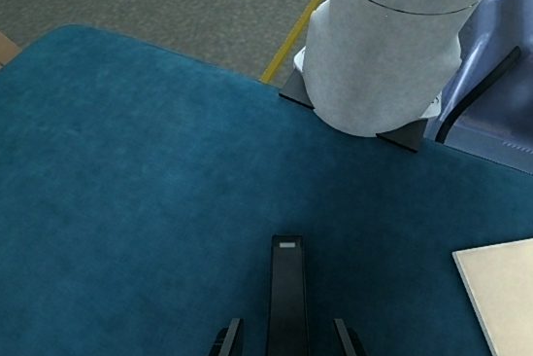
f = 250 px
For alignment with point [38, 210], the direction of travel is left.
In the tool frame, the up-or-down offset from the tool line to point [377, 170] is 4 in up.
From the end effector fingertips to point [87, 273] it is 7 in.
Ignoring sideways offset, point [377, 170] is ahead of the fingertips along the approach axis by 4 in.
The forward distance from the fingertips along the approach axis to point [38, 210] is 3 in.
